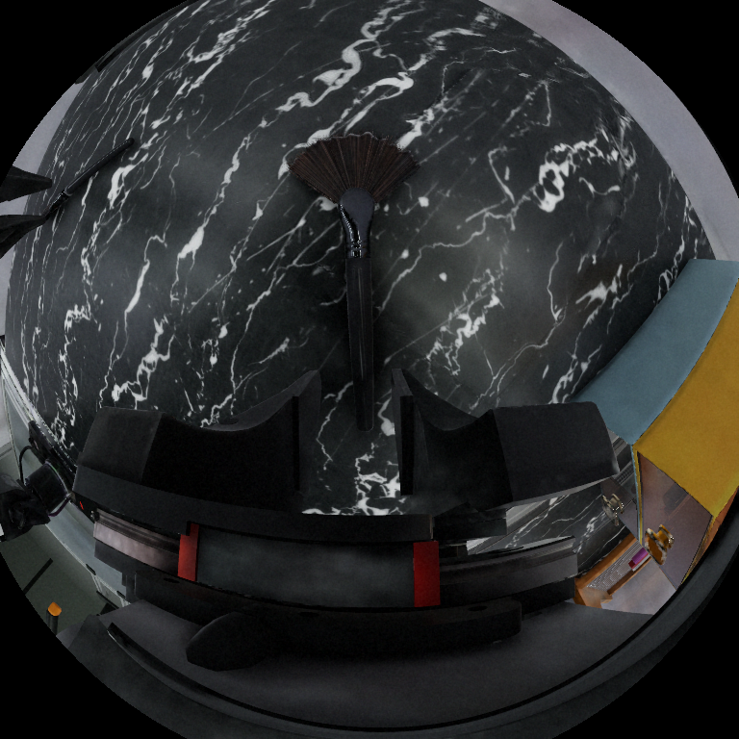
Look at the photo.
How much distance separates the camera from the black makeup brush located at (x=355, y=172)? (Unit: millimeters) Approximately 137 millimeters.
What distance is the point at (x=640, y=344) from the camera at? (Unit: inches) Approximately 6.1 inches.
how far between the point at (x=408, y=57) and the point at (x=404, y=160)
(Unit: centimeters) Approximately 10.5 centimeters.
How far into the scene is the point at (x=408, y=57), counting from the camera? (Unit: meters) Approximately 0.115 meters.
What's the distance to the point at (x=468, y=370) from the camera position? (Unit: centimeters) Approximately 18.0 centimeters.
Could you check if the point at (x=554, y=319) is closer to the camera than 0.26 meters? Yes.
